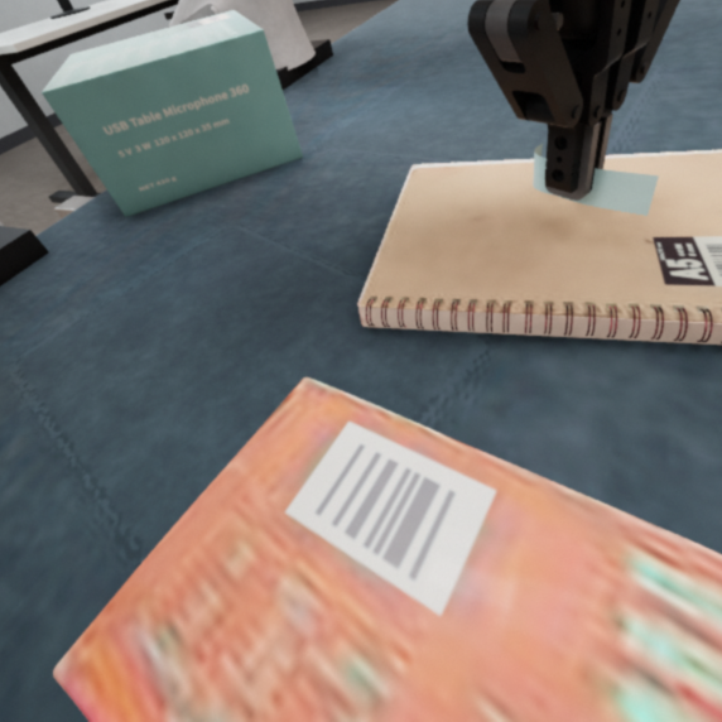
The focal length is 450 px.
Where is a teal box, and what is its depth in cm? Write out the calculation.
Location: (220, 107)
Edge pixels: (75, 143), (277, 76)
Size in pixels = √((277 - 75)² + (143 - 76)²) = 213 px
True size ≈ 16.0 cm
Distance = focal length × true size / size in pixels = 450 × 16.0 / 213 = 33.8 cm
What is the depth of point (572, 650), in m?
0.084
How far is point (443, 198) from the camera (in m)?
0.286
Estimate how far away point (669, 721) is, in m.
0.075
